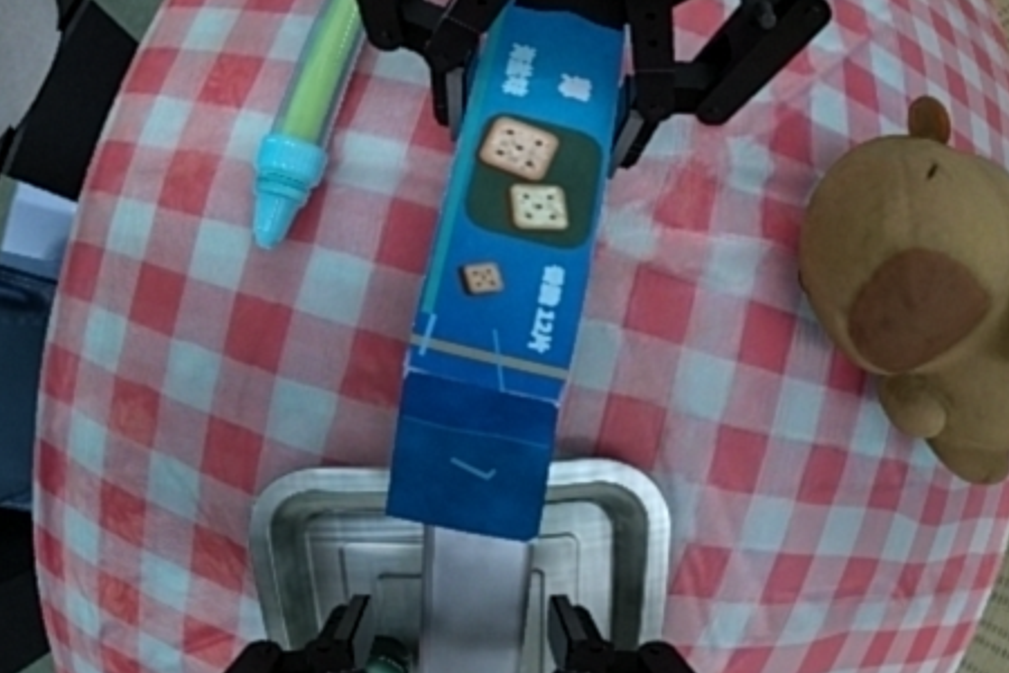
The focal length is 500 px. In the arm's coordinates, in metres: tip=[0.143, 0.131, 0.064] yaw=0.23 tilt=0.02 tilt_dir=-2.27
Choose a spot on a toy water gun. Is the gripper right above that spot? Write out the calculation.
Toy water gun: at (315, 93)
Spot straight below the gripper: (461, 593)
Gap right in the picture ≈ -0.062 m
Gap up in the picture ≈ 0.215 m
Picture right, in the arm's axes = (cos(yaw), sin(yaw)) = (cos(0.23), sin(0.23)) = (0.974, 0.228)
Picture up, in the arm's axes = (-sin(yaw), cos(yaw)) = (-0.228, 0.974)
Move = gap right × picture right + gap up × picture up = -0.062 × (0.974, 0.228) + 0.215 × (-0.228, 0.974) = (-0.109, 0.195) m
Target = tip + move = (0.143, 0.131) + (-0.109, 0.195) = (0.034, 0.326) m
Length of the move = √((-0.109)² + 0.195²) = 0.223 m
Lined up (within 0.02 m)? 0.223 ≥ 0.02, so no
